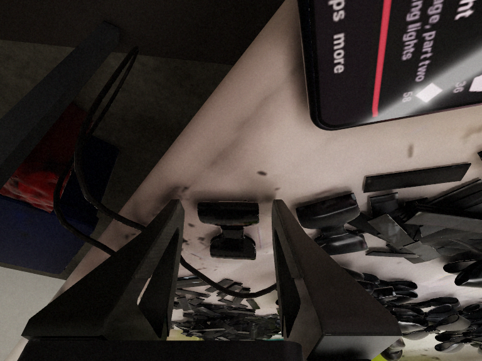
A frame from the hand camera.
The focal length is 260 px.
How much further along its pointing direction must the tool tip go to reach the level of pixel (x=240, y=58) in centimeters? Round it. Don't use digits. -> One centimetre
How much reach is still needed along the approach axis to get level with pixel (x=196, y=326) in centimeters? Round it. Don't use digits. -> Two centimetres
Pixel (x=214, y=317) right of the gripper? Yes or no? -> No
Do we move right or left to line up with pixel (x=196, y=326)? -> Left
